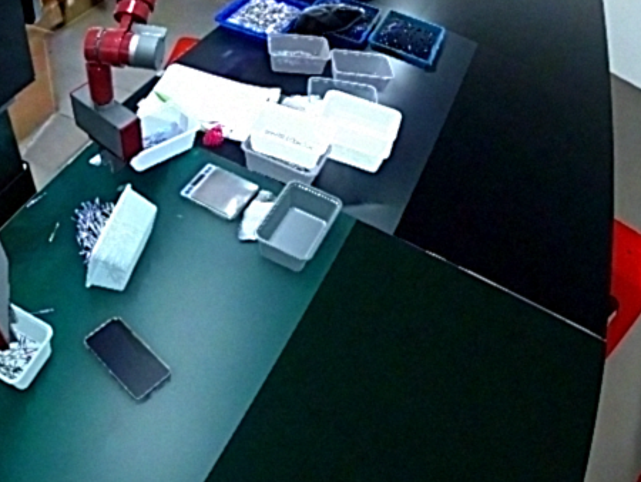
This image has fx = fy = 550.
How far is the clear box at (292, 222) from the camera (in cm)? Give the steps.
True size ≈ 11.5 cm
Endpoints: (269, 208), (321, 239)
Size in the image = √((321 − 269)² + (239 − 208)²) = 61 px
Distance = focal length × true size / size in the image = 550 × 11.5 / 61 = 103.7 cm
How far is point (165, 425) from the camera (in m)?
0.83
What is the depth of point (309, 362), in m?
0.92
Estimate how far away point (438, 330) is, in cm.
98.0
